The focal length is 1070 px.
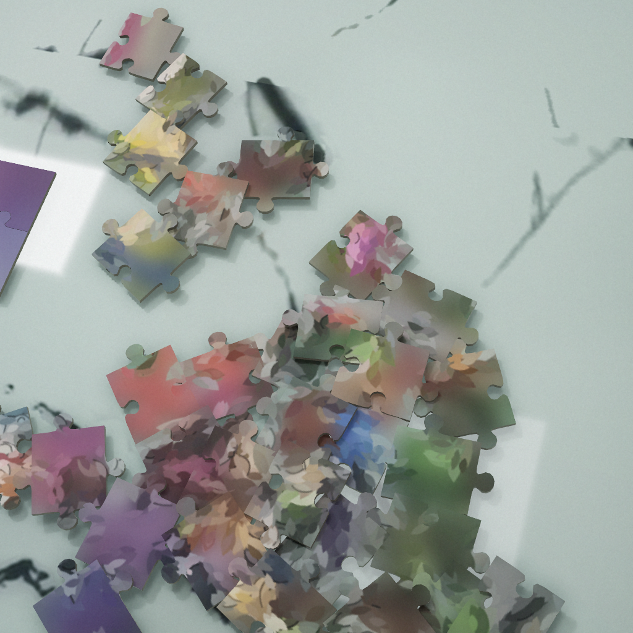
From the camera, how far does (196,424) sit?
0.414 meters

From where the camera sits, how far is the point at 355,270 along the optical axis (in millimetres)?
439

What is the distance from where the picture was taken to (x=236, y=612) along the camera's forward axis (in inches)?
15.07

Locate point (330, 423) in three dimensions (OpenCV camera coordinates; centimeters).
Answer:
(0.5, 4.1, 40.9)

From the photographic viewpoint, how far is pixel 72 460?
1.358 ft

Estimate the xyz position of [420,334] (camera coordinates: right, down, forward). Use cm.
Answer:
(4.1, 0.7, 42.4)

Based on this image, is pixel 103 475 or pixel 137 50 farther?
pixel 137 50

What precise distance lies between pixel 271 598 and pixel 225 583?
18 millimetres

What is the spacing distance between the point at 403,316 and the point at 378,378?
29mm

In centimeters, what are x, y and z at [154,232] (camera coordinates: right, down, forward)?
(-6.9, -3.6, 45.4)

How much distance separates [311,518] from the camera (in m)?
0.394

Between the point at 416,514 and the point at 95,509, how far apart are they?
12.1cm

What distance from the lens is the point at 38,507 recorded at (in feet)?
1.331

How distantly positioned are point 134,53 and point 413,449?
0.761ft

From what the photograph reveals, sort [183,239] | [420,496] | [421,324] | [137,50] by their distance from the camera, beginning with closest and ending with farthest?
[420,496], [421,324], [183,239], [137,50]

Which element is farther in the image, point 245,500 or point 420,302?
point 420,302

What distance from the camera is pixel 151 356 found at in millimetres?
431

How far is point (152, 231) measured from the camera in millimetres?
454

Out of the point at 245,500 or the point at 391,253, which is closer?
the point at 245,500

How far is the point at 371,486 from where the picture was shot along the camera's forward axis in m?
0.399

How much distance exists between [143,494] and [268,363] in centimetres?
7.0

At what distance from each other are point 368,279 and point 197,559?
13.1cm

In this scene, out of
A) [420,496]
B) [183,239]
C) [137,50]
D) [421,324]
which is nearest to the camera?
[420,496]
